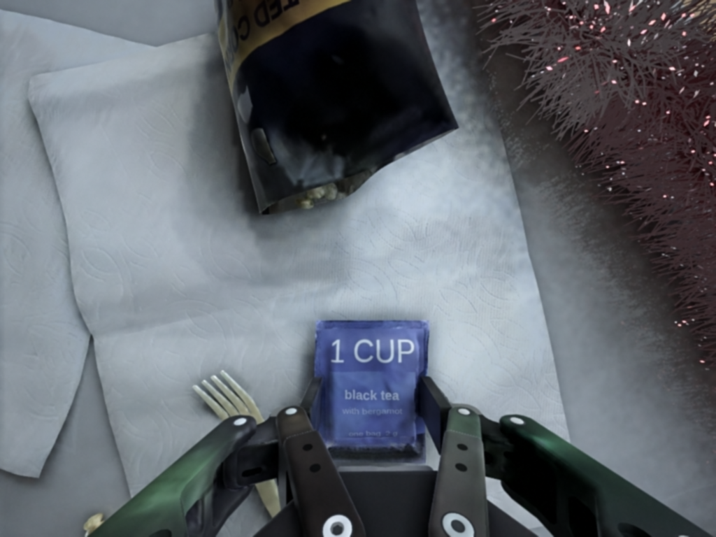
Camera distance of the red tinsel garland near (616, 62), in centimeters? 13.6cm.
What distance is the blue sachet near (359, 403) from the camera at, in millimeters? 142mm.
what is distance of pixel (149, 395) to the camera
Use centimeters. 16.0cm.
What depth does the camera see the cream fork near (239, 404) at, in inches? 6.2in.
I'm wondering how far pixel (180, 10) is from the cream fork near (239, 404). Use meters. 0.258m.
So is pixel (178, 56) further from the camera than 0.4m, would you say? No.
